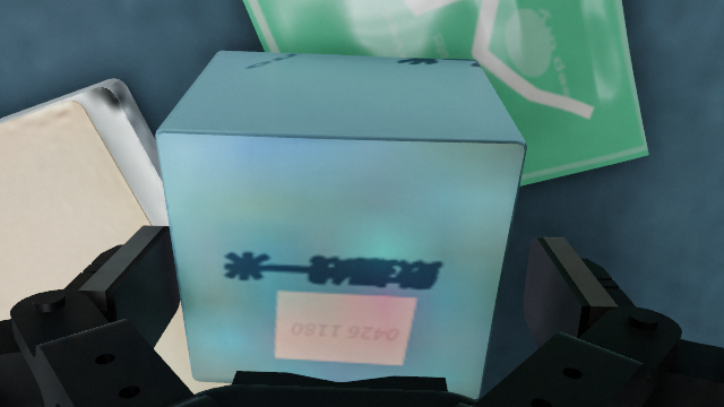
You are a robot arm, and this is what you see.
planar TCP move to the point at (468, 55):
3.2 cm to the right; 4.7 cm up
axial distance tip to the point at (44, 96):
4.6 cm
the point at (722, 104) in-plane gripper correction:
11.2 cm to the right; 3.1 cm up
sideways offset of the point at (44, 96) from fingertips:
9.7 cm to the left
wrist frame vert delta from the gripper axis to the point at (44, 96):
3.3 cm up
